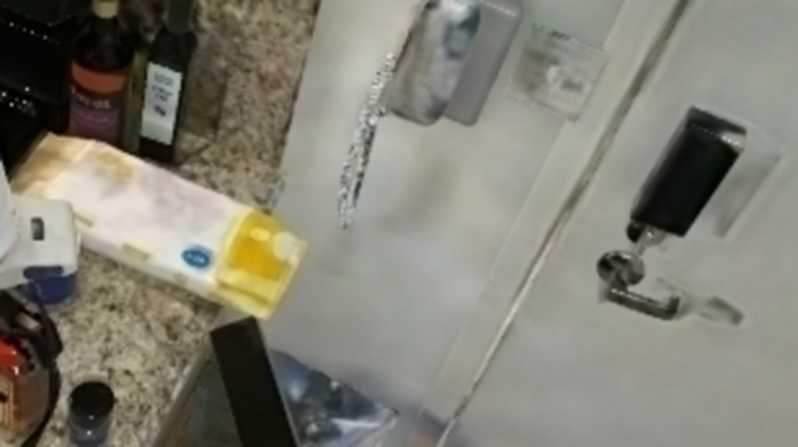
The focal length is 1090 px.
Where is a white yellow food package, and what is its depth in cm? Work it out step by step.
Location: (166, 236)
Opposite edges: (23, 164), (288, 279)
Span in the image = sqrt((288 - 23)**2 + (279 - 164)**2) = 289 px
Real span ~ 35.2 cm
Depth = focal length * real span / span in the image = 1090 * 35.2 / 289 = 132.8 cm
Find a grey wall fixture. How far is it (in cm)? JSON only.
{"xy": [437, 71], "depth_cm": 123.1}
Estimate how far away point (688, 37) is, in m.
1.196
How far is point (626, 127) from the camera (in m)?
1.303
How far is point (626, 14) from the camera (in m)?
1.206
